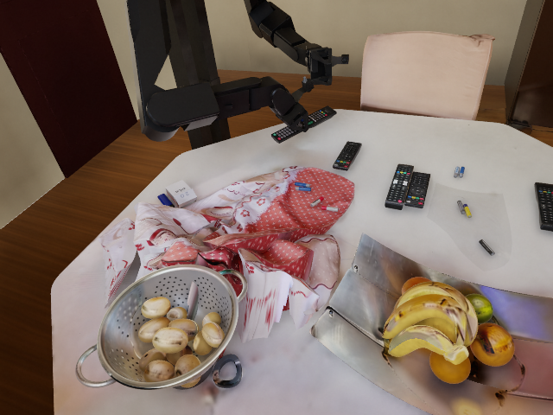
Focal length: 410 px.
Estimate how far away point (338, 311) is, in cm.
75.7
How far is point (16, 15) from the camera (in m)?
2.243
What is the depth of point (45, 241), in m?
2.259
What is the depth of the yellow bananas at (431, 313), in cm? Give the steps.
Actual span ≈ 11.9 cm
Edge pixels: (427, 349), (436, 281)
Apparent span = √((436 - 427)² + (349 - 281)²) = 69 px
Depth = focal length · actual span / apparent span = 410 · 11.9 / 69 = 70.7 cm
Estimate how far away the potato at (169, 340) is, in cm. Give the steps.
Actual span ≈ 6.0 cm
Edge pixels: (152, 340), (187, 340)
Apparent span = 187 - 152 = 35 px
Depth = focal length · actual span / apparent span = 410 · 6.0 / 35 = 70.3 cm
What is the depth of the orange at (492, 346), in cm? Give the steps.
Actual span ≈ 6.7 cm
Edge pixels: (486, 364), (501, 326)
Apparent span = √((501 - 486)² + (364 - 326)²) = 41 px
Depth = focal length · actual span / apparent span = 410 · 6.7 / 41 = 67.0 cm
